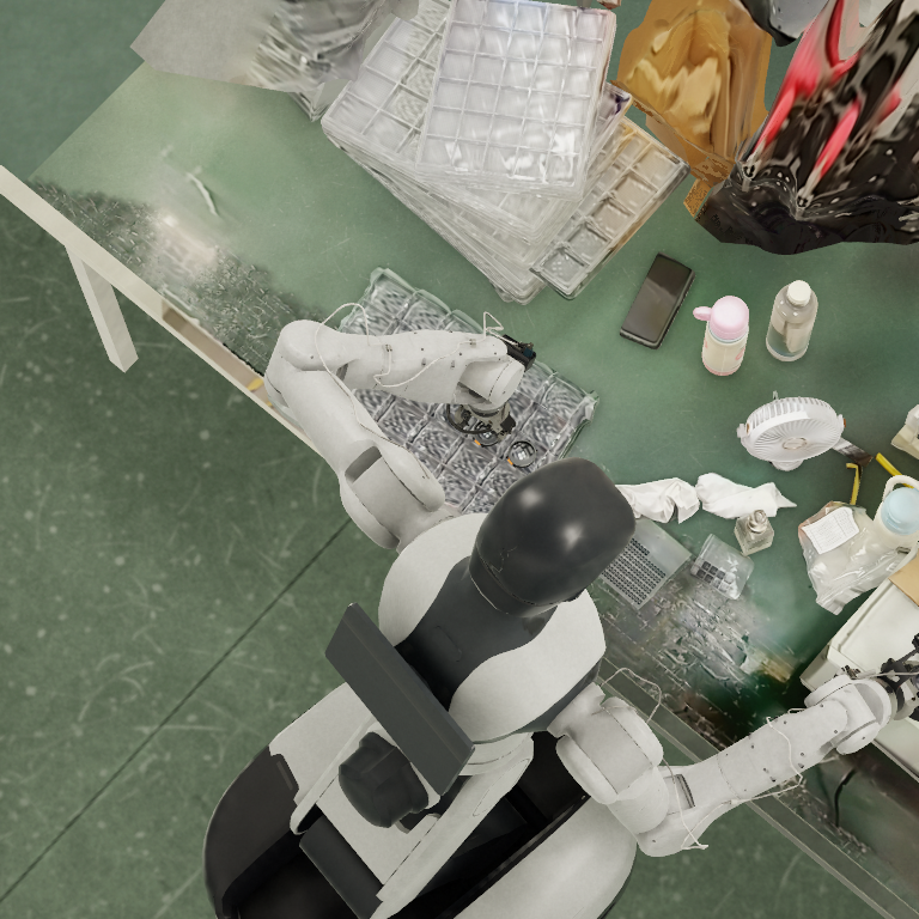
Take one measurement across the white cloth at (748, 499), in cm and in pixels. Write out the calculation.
Real size ~ 16.7 cm
Opposite edges: (696, 491), (795, 506)
Size in the image = sqrt((795 - 696)**2 + (506 - 491)**2) = 100 px
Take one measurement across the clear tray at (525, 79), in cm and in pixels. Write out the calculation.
Real size ~ 28.2 cm
Opposite edges: (434, 76), (598, 108)
Size in the image = sqrt((598 - 434)**2 + (108 - 76)**2) = 167 px
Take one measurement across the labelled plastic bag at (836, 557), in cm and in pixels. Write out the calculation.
Real size ~ 14.6 cm
Opposite edges: (812, 585), (871, 519)
Size in the image = sqrt((871 - 812)**2 + (585 - 519)**2) = 89 px
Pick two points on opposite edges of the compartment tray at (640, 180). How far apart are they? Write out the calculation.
Real size ~ 31.4 cm
Opposite edges: (548, 287), (659, 141)
Size in the image = sqrt((659 - 548)**2 + (287 - 141)**2) = 183 px
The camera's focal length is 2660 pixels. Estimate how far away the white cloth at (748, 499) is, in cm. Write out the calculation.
Distance from the camera = focal length * real size / size in the image = 2660 * 16.7 / 100 = 444.2 cm
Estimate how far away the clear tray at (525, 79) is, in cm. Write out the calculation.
Distance from the camera = focal length * real size / size in the image = 2660 * 28.2 / 167 = 449.2 cm
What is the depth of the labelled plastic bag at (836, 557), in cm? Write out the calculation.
Distance from the camera = focal length * real size / size in the image = 2660 * 14.6 / 89 = 436.4 cm
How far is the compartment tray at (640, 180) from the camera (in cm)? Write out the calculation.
Distance from the camera = focal length * real size / size in the image = 2660 * 31.4 / 183 = 456.4 cm
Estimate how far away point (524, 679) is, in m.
3.685
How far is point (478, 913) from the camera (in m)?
4.568
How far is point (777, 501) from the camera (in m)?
4.410
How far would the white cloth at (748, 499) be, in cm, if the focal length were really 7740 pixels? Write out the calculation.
Distance from the camera = focal length * real size / size in the image = 7740 * 16.7 / 100 = 1292.6 cm
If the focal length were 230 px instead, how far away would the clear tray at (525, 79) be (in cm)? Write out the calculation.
Distance from the camera = focal length * real size / size in the image = 230 * 28.2 / 167 = 38.8 cm
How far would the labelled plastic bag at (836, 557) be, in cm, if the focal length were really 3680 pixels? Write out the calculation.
Distance from the camera = focal length * real size / size in the image = 3680 * 14.6 / 89 = 603.7 cm
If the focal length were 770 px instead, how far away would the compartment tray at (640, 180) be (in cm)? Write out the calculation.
Distance from the camera = focal length * real size / size in the image = 770 * 31.4 / 183 = 132.1 cm
